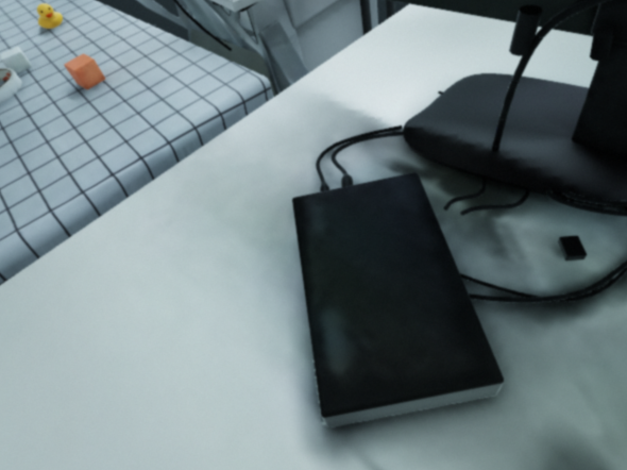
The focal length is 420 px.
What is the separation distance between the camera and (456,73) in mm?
504

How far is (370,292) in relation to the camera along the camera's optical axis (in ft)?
1.002

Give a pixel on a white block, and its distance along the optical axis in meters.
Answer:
(16,60), 0.717 meters

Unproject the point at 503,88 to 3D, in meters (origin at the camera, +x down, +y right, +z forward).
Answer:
(-0.159, 0.206, 0.455)

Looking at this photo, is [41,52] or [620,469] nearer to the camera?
[620,469]

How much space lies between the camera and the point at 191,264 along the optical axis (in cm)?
38.9

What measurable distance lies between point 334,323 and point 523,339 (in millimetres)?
135

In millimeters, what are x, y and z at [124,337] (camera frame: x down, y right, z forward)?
(85, -155, 353)

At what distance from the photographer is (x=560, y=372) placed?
28.0 cm

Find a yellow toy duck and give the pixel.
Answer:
(45, 18)

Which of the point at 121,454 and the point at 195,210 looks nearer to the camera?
the point at 121,454

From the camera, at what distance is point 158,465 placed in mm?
287

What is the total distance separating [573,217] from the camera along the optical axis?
353 mm

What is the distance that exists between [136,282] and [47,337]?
0.083m

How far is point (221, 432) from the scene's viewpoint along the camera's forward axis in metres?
0.293

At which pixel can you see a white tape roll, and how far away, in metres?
(13, 82), 0.682 metres

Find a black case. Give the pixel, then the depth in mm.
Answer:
(392,313), 293 mm

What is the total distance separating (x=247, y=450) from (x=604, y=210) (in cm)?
33.0

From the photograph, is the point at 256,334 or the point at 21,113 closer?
the point at 256,334

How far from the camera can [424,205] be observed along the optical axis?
0.347 metres

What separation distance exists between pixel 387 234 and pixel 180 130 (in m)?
0.343

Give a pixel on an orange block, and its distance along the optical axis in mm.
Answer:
[89,72], 644 mm
